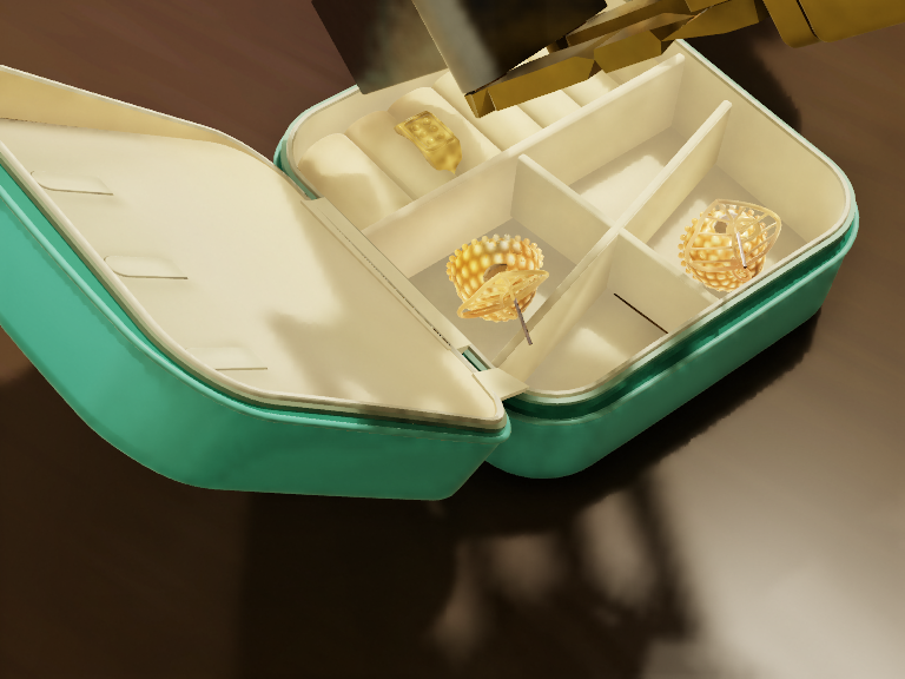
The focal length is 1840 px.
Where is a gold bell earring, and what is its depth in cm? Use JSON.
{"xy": [740, 238], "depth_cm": 37.1}
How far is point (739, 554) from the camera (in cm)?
36.1
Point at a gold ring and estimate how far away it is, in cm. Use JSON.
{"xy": [447, 153], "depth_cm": 39.0}
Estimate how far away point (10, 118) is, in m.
0.332
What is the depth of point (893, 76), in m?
0.448
